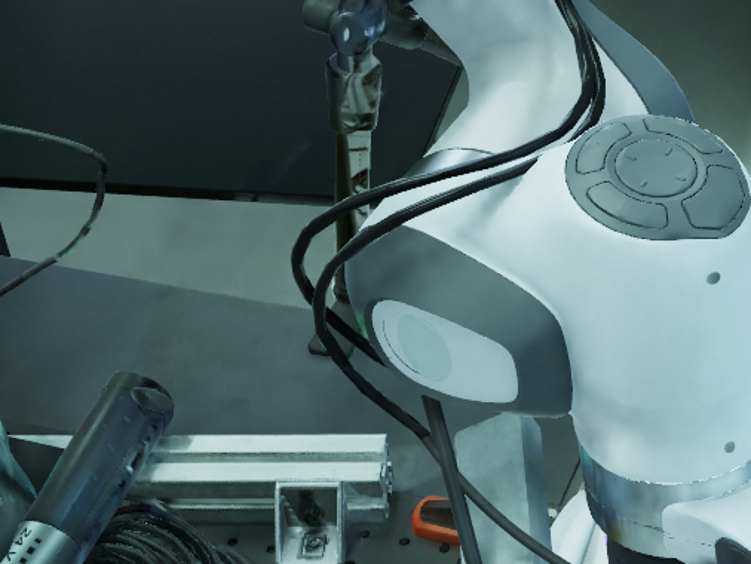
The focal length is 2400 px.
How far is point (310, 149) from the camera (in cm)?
175.3
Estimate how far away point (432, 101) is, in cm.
178.9
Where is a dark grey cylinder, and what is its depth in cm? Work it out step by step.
Pixel: (104, 432)
Edges: (19, 525), (83, 561)
Size in the image = √((83 − 19)² + (561 − 525)²) = 73 px
Actual size ≈ 4.1 cm
Depth = focal length × actual size ÷ size in the image = 2400 × 4.1 ÷ 73 = 134.8 cm
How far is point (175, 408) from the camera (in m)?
1.55
